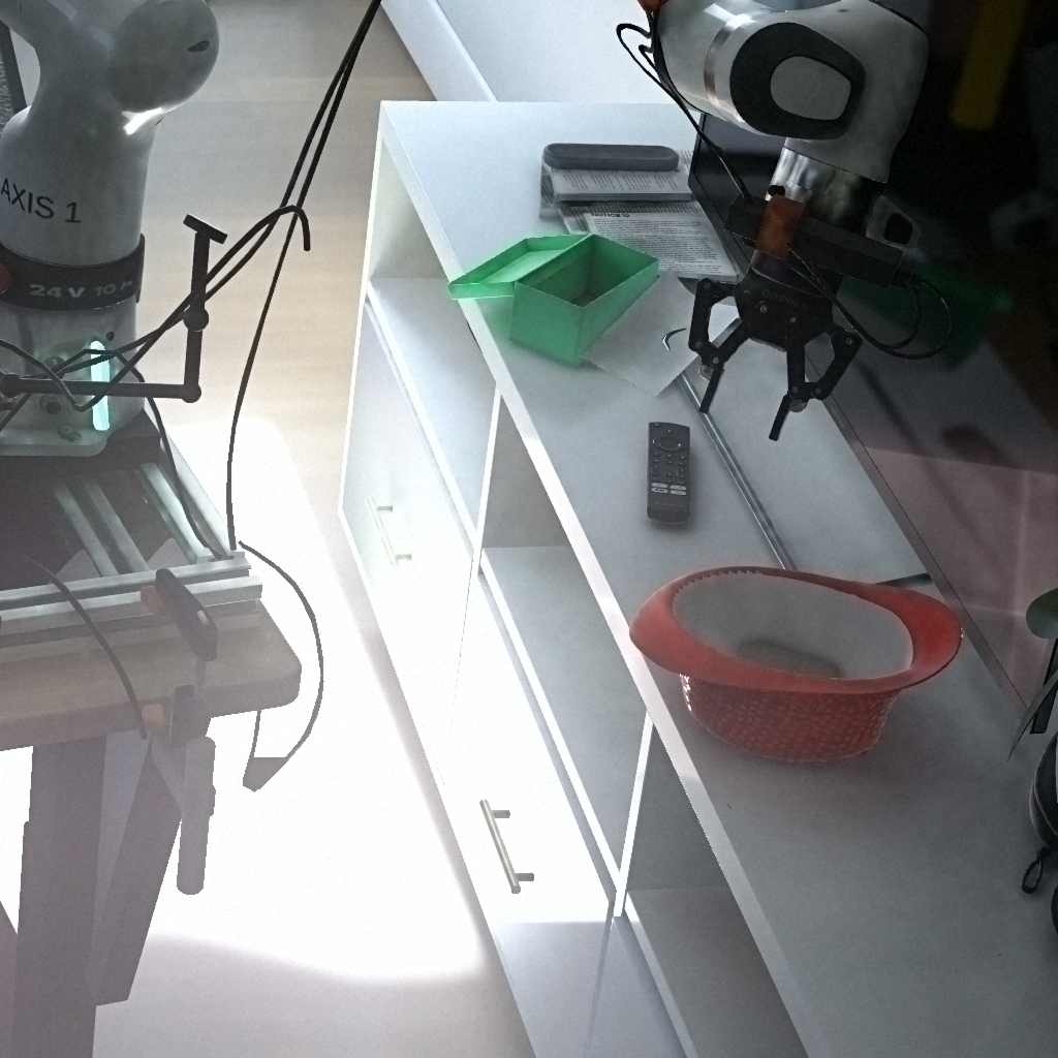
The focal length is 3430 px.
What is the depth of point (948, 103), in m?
2.812
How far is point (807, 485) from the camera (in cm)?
303.2
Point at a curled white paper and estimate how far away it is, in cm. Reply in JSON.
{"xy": [634, 331], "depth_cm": 321.4}
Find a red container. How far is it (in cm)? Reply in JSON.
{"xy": [856, 634], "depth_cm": 270.7}
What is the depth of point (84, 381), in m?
1.864
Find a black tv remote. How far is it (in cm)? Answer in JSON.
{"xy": [662, 504], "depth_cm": 293.7}
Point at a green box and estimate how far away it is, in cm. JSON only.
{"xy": [584, 273], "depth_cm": 328.1}
